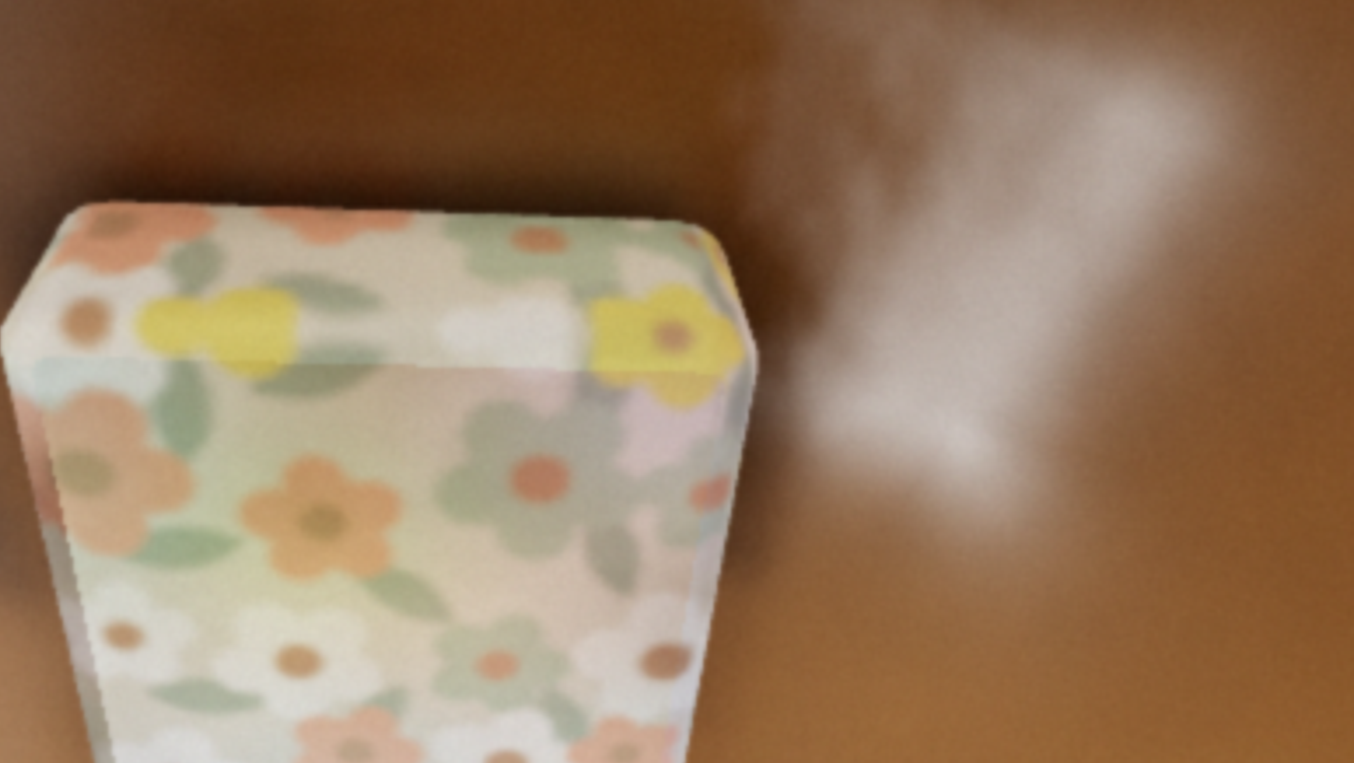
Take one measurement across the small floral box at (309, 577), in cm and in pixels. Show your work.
Actual span ≈ 5.2 cm
Edges: (52, 577), (716, 577)
Span in pixels = 716 - 52 = 664 px
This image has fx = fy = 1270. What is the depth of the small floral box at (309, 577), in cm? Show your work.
Depth = focal length * actual span / span in pixels = 1270 * 5.2 / 664 = 9.9 cm
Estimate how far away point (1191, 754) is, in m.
0.150
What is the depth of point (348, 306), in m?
0.088
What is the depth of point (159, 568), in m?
0.098
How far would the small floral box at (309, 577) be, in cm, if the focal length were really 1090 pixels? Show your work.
Depth = focal length * actual span / span in pixels = 1090 * 5.2 / 664 = 8.5 cm
